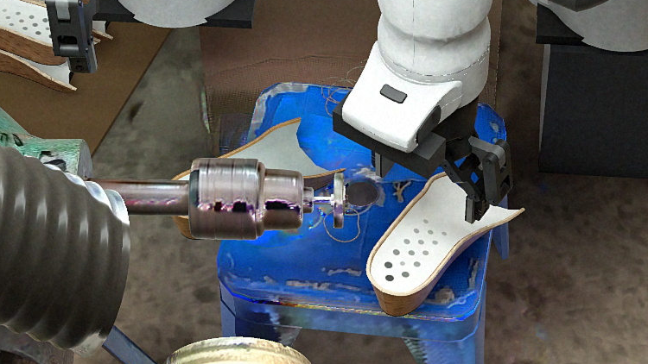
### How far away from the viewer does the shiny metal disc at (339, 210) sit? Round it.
1.2 m

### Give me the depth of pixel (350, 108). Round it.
1.4 m

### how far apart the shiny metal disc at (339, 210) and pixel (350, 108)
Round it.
0.2 m

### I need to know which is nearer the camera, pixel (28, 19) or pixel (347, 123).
Pixel (347, 123)

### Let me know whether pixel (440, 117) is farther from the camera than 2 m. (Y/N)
N

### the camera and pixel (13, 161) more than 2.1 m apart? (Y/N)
N

